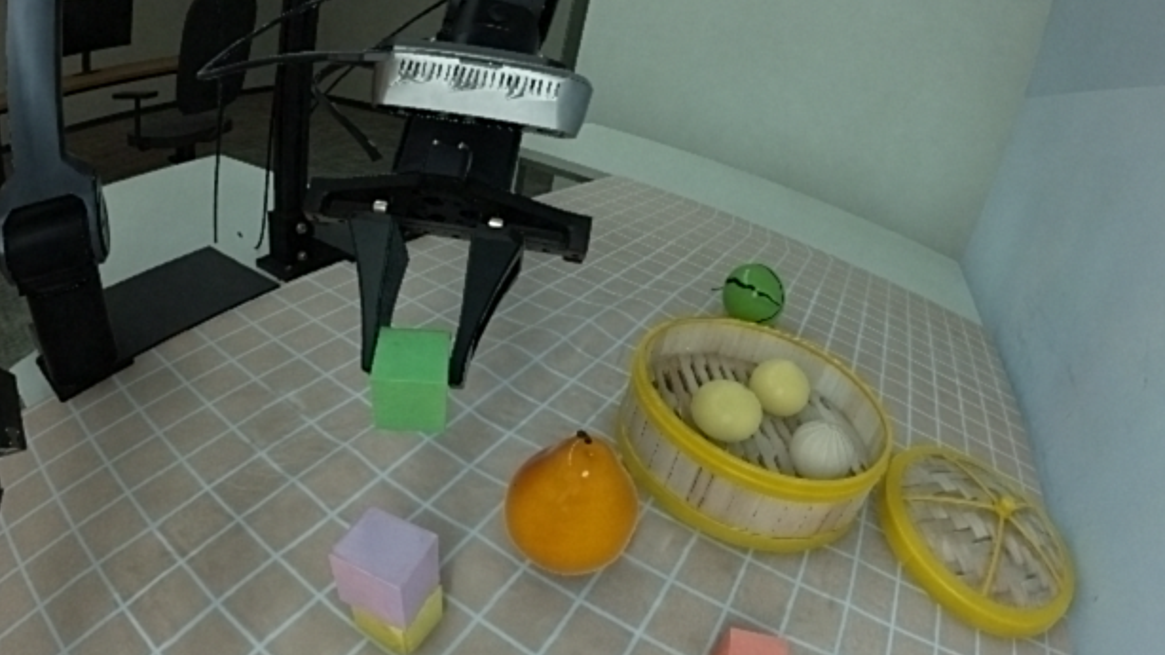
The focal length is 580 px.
> how long the green cube at (424, 354) in real life
Measure in centimetres. Roughly is fine.
Somewhere around 5 cm.
> Which is further off, the purple cube at (403, 570) or the orange fruit at (592, 498)?
The farther one is the orange fruit.
> The green cube at (424, 354) is how far from the camera (centimetres)? Roughly is fine.
Maybe 24 cm.
> How wide does the orange fruit at (592, 498) measure (centimetres)? Roughly is fine.
I'd put it at 8 cm.
